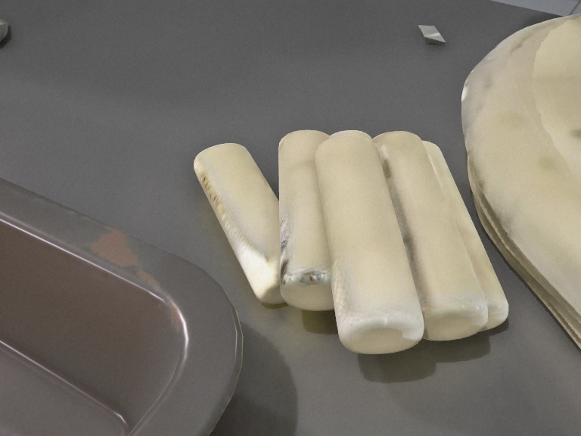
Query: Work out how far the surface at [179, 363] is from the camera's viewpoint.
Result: 0.131 m
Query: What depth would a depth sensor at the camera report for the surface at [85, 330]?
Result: 0.164 m
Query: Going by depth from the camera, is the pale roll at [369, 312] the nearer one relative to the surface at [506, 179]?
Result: yes
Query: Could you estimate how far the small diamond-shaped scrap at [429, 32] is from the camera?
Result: 0.331 m
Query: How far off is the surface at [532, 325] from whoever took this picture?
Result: 0.192 m
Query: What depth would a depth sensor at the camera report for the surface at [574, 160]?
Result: 0.198 m
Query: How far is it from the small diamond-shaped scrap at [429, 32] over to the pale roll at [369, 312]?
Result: 0.224 m
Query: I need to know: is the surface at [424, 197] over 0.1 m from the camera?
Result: yes
